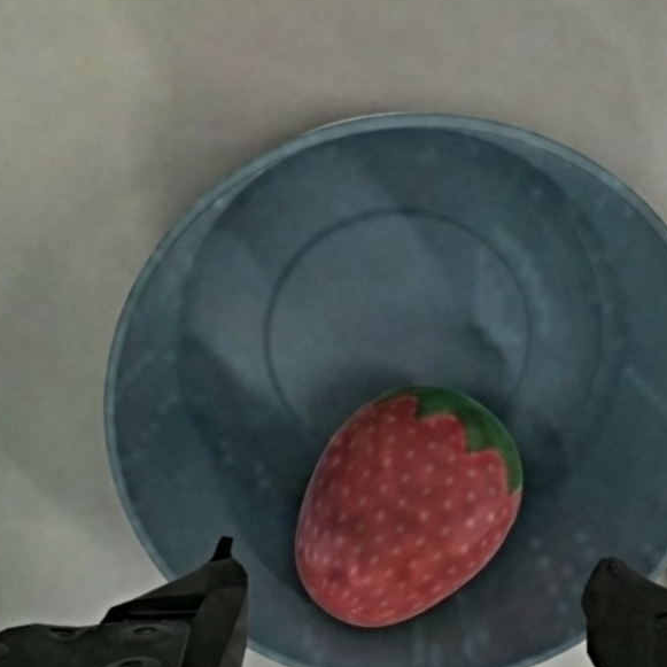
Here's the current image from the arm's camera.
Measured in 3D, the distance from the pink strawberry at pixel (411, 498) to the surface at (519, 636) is 37 millimeters.
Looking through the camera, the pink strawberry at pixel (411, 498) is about 180 millimeters away.
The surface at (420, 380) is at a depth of 216 millimeters.
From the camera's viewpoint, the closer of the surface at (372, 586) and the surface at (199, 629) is the surface at (199, 629).
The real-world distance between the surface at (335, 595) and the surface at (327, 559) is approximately 7 millimeters.
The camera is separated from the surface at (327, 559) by 182 millimeters.
